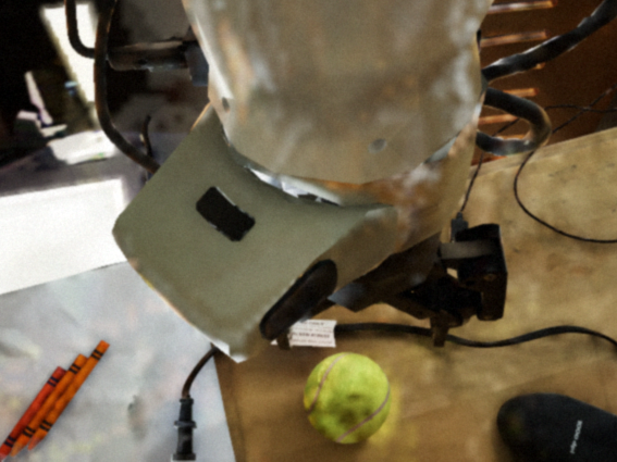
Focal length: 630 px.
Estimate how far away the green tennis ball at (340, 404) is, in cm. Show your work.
True span ≈ 6.1 cm
Edges: (316, 429), (379, 366)
Apparent span = √((379 - 316)² + (429 - 366)²) = 89 px
Distance = focal length · true span / apparent span = 630 · 6.1 / 89 = 43.2 cm
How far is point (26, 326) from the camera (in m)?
0.501
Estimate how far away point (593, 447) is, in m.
0.444
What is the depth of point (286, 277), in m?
0.186
